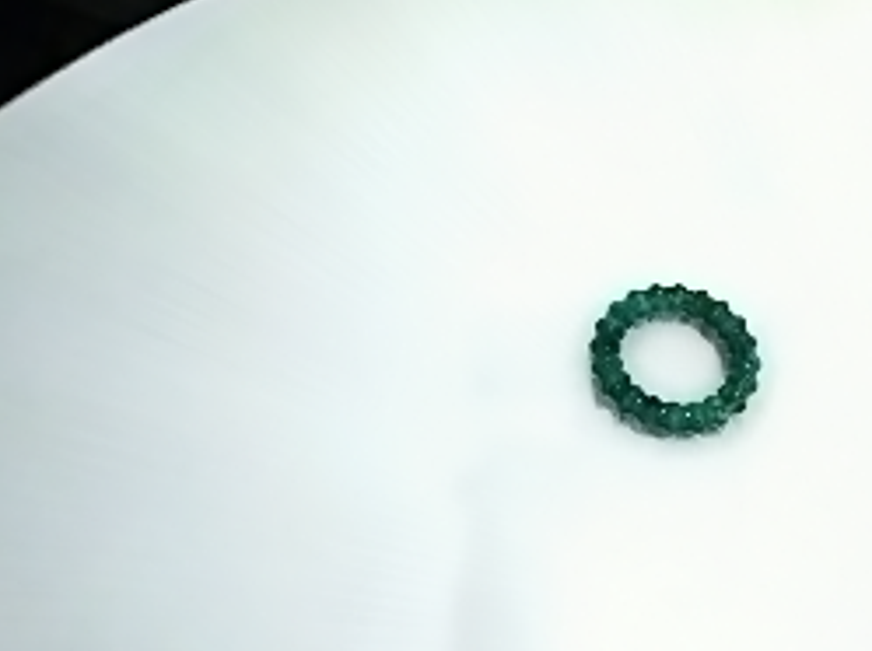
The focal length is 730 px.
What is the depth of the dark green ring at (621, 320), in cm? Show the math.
True span ~ 6.2 cm
Edges: (596, 336), (759, 383)
Span in the image = sqrt((759 - 596)**2 + (383 - 336)**2) = 170 px
Depth = focal length * true span / span in the image = 730 * 6.2 / 170 = 26.6 cm
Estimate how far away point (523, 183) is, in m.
0.320
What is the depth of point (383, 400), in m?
0.268
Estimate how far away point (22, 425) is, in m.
0.258
